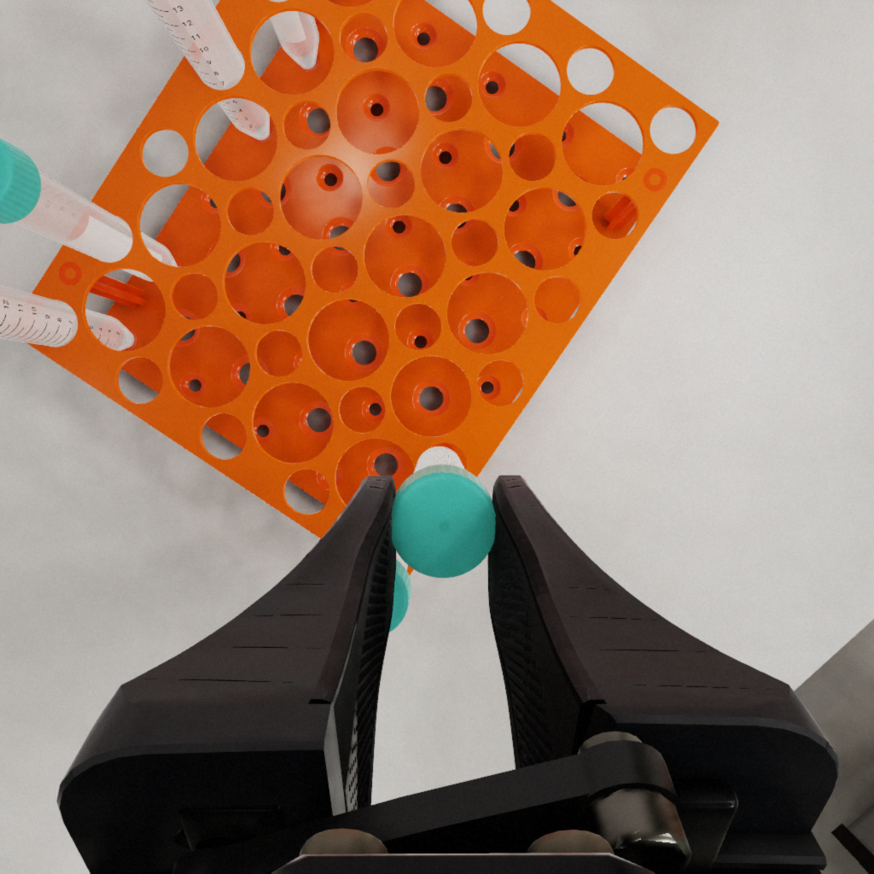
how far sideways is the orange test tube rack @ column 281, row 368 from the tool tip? Left: 7.0 centimeters
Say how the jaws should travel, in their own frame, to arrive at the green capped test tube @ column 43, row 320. Left: 13.1 centimeters; up: 1.5 centimeters; forward: 8.5 centimeters
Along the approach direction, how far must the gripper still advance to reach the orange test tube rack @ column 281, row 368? 14.0 centimeters
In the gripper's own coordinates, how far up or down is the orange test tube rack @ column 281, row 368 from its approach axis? Down: 2.3 centimeters
